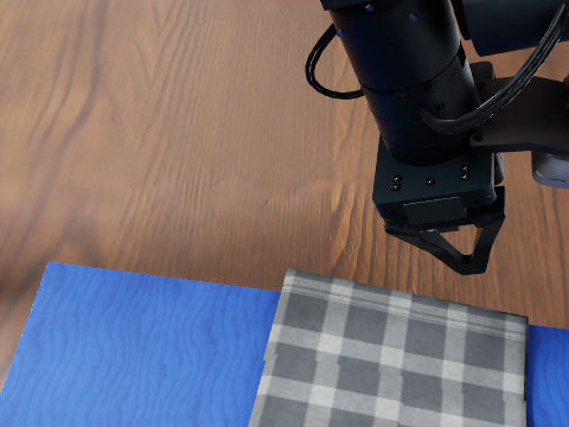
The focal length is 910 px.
Query: The spot at (402, 39) closer than the spot at (52, 158)?
A. No B. Yes
Result: B
Query: Find the distance between the spot at (461, 260) and the spot at (23, 250).
A. 387 mm B. 270 mm
Result: A
Query: What is the depth value of the spot at (430, 112)?
A. 465 mm B. 262 mm
Result: A
